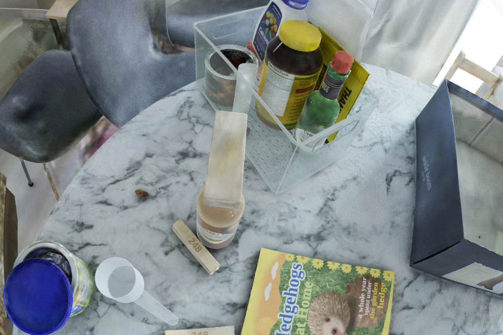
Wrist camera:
What does the wooden block @ x=224, y=125 measure across (m)?
0.025 m
How far away does the blue lid @ x=33, y=298 sit from the point where this was shot (m)?
0.255 m
which is deeper the wooden block @ x=224, y=125 or the chair @ x=51, y=126
the chair
